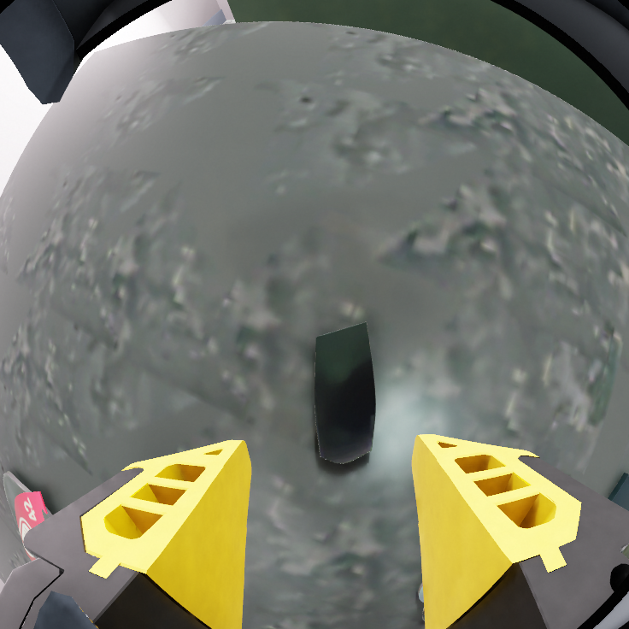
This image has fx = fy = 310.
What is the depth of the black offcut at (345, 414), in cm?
14.0
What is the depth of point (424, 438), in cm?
8.2
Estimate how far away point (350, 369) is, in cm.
13.1
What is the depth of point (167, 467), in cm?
6.6
